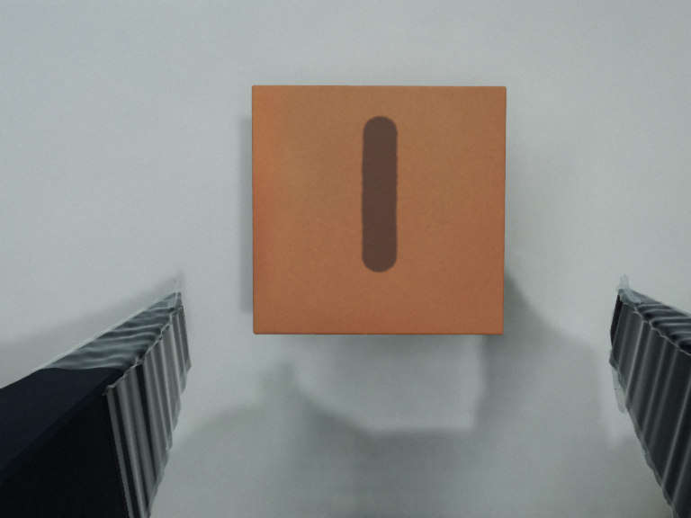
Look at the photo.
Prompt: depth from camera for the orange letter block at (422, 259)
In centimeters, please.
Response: 16.4 centimeters.

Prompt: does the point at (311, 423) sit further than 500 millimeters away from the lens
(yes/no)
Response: No.

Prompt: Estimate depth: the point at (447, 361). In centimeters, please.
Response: 21.5 centimeters.

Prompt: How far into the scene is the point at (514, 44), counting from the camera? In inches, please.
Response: 8.3 inches.

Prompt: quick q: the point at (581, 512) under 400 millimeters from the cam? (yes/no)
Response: Yes.

